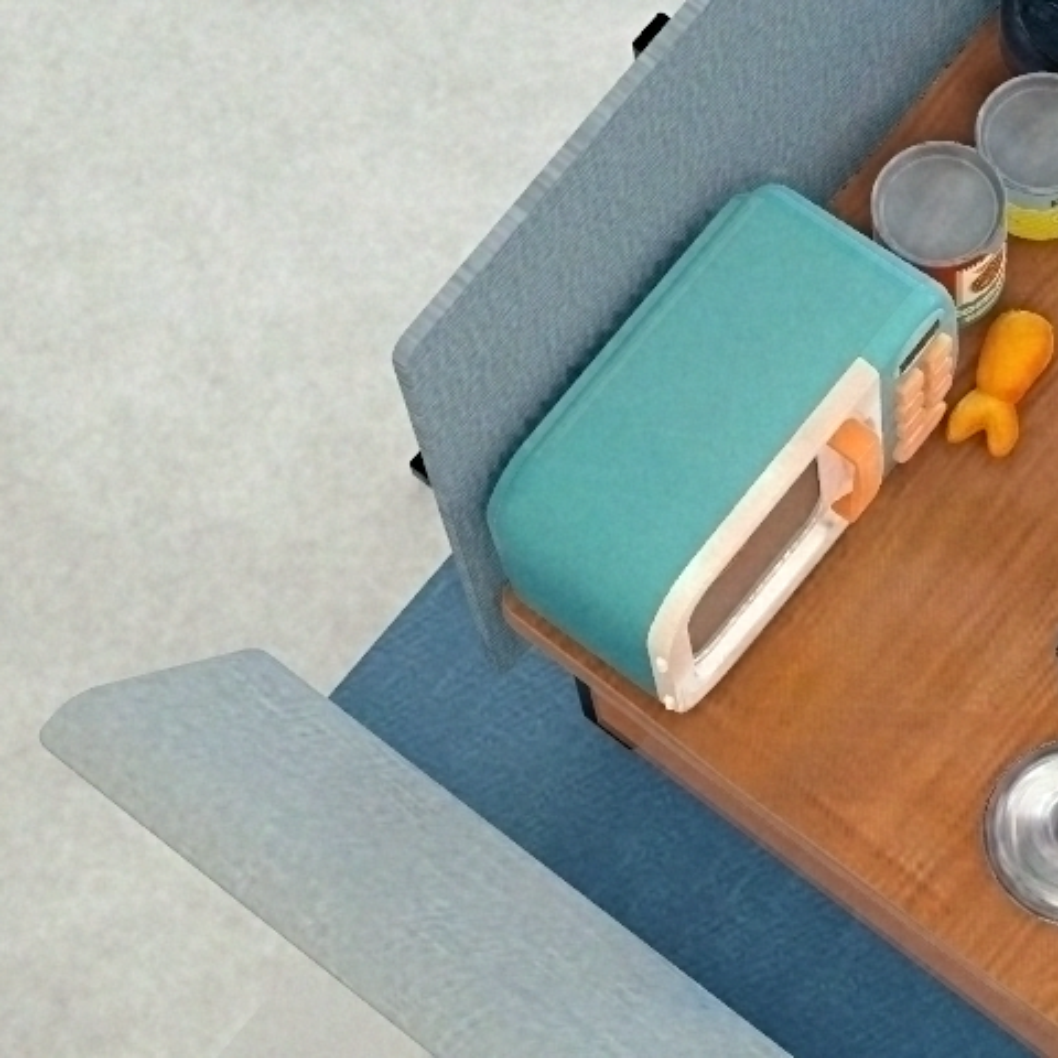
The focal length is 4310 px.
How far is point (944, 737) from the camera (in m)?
2.09
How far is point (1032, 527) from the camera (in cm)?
212.9
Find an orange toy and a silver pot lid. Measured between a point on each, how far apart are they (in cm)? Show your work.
Orange toy: pixel (1012, 338), depth ≈ 214.0 cm
Silver pot lid: pixel (1056, 812), depth ≈ 206.2 cm
Offset in the image plane ≈ 23.1 cm
Depth offset = 214.0 − 206.2 = 7.8 cm
Distance = √(offset in the image plane² + depth offset²) = √(23.1² + 7.8²) = 24.4 cm
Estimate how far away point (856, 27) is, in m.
2.09
